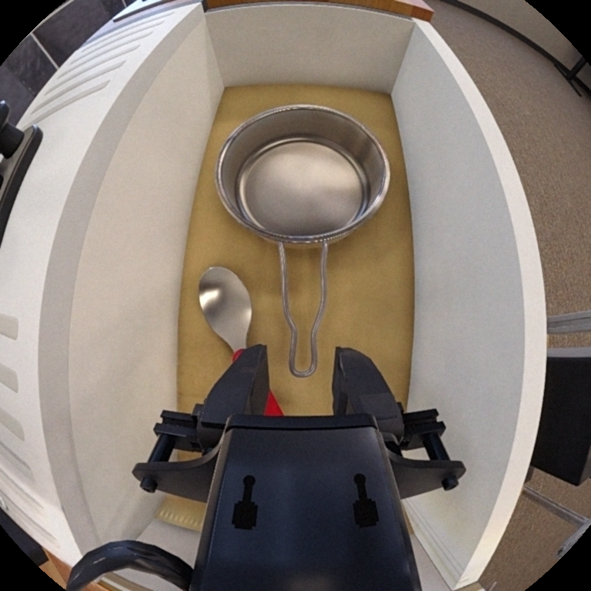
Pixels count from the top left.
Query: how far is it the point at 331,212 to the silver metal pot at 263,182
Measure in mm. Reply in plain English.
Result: I get 48 mm.
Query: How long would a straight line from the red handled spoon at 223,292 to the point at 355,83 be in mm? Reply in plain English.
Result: About 201 mm apart.
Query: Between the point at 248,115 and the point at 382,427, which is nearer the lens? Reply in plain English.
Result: The point at 382,427 is nearer.
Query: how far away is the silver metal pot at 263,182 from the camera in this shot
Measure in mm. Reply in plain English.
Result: The silver metal pot at 263,182 sits about 155 mm away.
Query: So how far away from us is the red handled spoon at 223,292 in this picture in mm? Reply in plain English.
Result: I'd estimate 148 mm.
